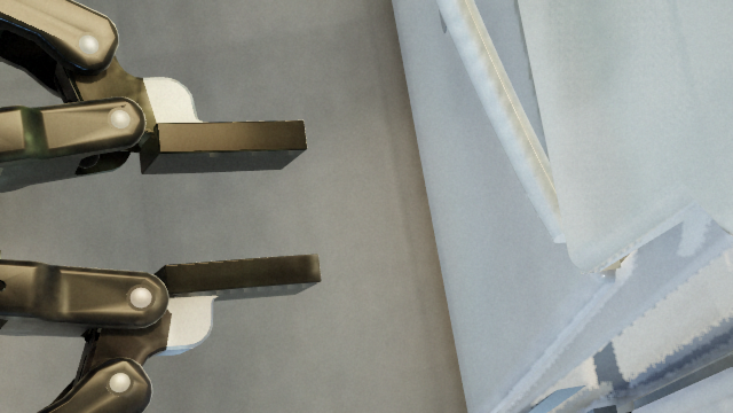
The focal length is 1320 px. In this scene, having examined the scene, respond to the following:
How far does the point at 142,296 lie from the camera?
29.1cm

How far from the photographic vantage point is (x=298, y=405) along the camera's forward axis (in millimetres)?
1146

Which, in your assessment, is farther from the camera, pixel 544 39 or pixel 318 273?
pixel 544 39

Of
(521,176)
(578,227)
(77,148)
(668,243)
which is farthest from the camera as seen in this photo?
(521,176)

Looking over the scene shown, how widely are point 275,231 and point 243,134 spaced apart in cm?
87.2

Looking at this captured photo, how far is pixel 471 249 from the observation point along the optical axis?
71.0cm

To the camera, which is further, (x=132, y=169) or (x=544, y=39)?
(x=132, y=169)

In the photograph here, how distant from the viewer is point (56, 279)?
0.28 meters

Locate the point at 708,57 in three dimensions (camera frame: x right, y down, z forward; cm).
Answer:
(6.7, -2.9, 26.0)

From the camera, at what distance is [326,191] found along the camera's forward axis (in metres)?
1.19

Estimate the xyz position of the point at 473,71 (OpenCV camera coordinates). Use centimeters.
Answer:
(3.3, -4.2, 41.3)

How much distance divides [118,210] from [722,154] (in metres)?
0.98

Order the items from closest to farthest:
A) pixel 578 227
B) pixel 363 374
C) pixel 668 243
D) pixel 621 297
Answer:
1. pixel 668 243
2. pixel 578 227
3. pixel 621 297
4. pixel 363 374

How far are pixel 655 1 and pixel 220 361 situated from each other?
3.000ft

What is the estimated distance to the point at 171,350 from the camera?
0.30 m

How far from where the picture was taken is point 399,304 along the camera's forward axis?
1.16 metres

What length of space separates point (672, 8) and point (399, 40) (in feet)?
2.98

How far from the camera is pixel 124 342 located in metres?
0.29

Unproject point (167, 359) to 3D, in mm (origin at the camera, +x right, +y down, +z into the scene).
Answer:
(-174, 134, 1159)

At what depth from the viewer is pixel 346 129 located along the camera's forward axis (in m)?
1.20

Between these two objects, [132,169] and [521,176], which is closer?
[521,176]

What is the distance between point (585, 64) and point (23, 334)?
0.15m

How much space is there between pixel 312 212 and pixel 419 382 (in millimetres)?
179
